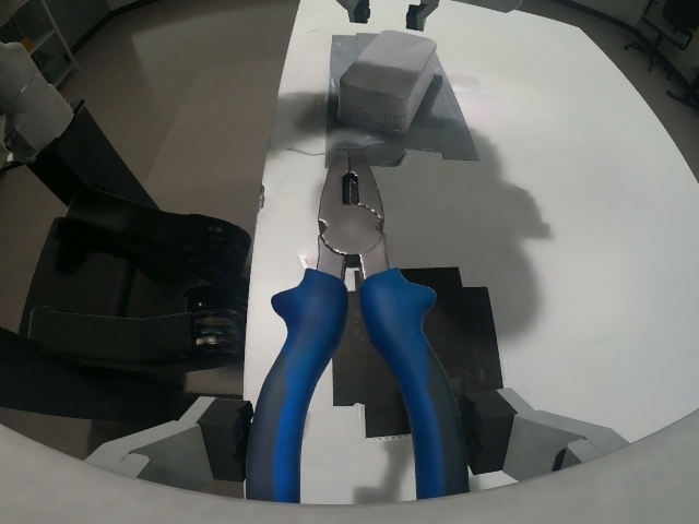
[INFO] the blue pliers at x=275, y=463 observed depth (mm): 67
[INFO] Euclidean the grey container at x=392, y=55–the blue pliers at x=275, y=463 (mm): 418
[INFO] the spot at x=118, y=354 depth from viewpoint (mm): 461
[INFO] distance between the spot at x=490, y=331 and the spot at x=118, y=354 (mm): 562
